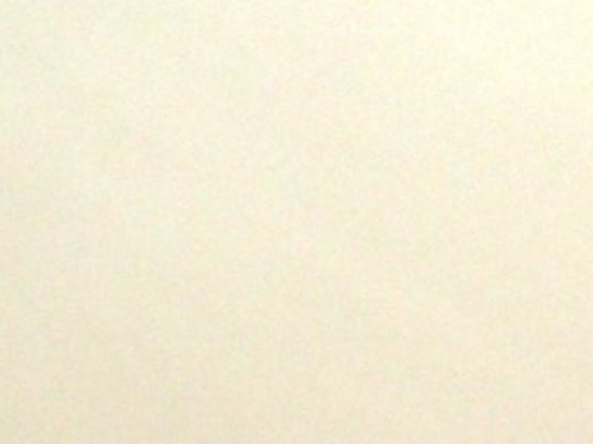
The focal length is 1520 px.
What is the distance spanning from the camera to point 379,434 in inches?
9.00

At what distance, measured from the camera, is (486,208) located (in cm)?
27.7

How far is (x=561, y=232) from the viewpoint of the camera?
0.277 metres

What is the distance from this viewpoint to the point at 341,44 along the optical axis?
0.306 m

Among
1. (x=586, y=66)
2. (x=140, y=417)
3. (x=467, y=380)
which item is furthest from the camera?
(x=586, y=66)

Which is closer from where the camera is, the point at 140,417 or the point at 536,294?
the point at 140,417

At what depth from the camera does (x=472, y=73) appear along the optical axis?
310 mm

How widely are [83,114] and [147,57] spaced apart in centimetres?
2.4

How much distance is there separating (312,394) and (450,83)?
0.313ft

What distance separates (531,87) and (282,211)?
0.074 metres

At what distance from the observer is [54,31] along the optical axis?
28.6cm

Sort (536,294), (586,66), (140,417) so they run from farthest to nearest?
(586,66) → (536,294) → (140,417)

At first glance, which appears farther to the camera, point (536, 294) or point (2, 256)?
point (536, 294)

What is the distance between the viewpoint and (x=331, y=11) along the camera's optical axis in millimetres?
315

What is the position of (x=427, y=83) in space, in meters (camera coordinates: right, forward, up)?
(0.026, 0.303, 0.027)

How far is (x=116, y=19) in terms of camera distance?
0.965 ft

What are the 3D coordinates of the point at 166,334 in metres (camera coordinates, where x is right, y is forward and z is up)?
(-0.020, 0.233, -0.017)

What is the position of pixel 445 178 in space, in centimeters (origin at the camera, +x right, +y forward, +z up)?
(2.7, 28.1, 0.8)

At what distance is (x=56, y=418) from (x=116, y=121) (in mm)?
72

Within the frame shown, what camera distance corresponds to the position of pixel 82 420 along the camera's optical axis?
216 millimetres

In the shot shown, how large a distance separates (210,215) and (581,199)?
2.89 inches

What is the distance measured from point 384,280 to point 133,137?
0.169 feet

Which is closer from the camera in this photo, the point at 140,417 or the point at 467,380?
the point at 140,417
